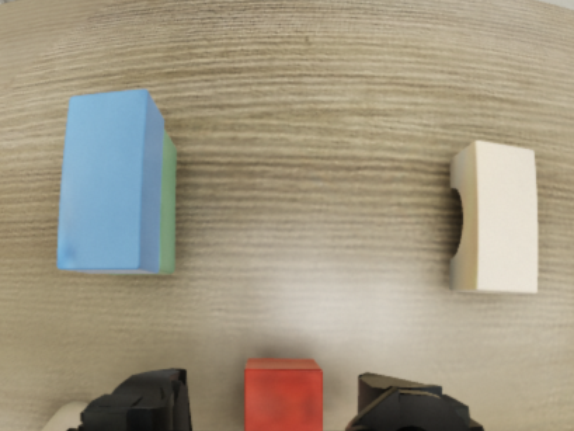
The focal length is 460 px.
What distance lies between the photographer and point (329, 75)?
0.211 metres

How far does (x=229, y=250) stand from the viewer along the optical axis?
194 millimetres

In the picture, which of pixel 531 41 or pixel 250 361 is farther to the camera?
pixel 531 41

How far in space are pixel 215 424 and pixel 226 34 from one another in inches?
7.07

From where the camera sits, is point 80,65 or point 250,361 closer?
point 250,361

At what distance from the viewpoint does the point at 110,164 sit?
139mm

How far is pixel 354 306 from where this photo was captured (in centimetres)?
19.3

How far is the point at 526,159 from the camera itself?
0.584 feet

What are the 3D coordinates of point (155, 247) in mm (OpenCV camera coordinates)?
(-45, 11, 155)

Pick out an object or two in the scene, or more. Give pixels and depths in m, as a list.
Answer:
- natural wood bridge block [490, 266]: 0.169 m
- blue block [98, 222]: 0.136 m

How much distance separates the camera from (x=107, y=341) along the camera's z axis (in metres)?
0.185

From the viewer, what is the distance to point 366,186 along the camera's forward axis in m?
0.202

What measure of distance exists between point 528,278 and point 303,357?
100 millimetres

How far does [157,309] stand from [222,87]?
0.104 meters

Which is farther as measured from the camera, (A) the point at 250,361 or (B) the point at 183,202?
(B) the point at 183,202

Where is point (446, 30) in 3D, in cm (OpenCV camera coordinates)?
(8.2, -9.8, 21.9)

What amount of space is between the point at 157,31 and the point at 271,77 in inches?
2.44

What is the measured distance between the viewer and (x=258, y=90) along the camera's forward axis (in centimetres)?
20.8
